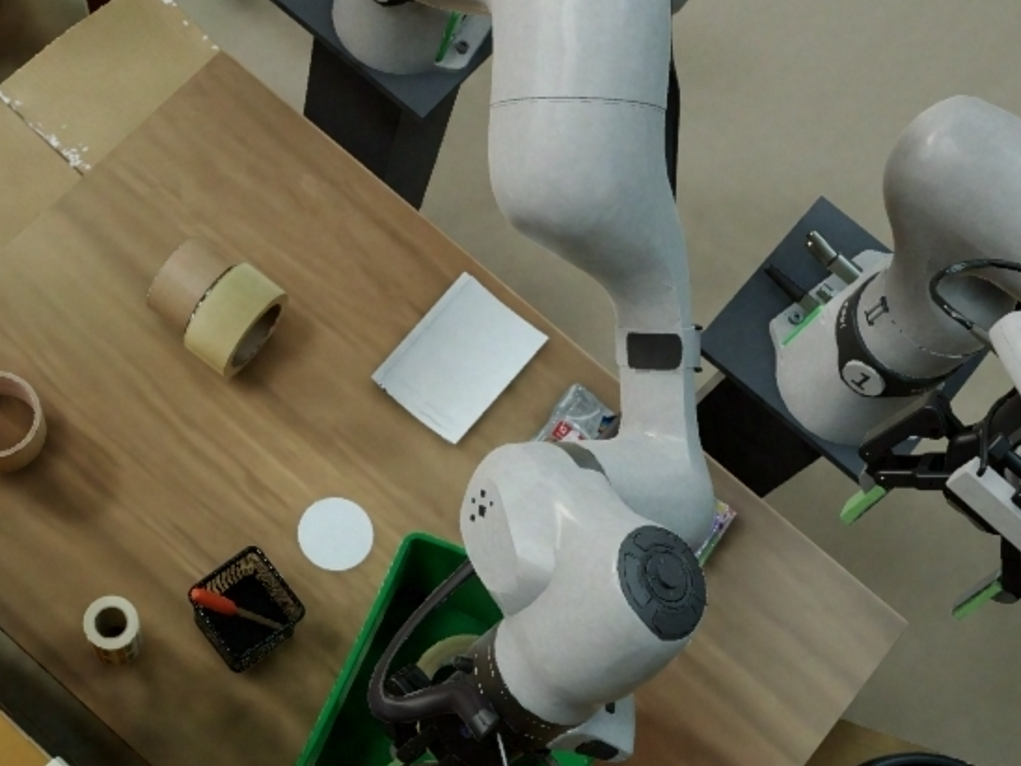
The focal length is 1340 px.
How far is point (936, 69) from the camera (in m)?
2.396
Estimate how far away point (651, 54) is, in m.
0.806
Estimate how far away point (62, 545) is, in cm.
126.8
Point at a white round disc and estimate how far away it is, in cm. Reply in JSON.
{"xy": [334, 539], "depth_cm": 129.4}
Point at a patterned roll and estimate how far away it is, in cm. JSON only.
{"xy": [114, 610], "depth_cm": 118.1}
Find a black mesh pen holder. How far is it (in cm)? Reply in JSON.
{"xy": [222, 629], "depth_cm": 125.9}
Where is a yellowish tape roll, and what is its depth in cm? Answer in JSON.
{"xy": [250, 302], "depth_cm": 124.6}
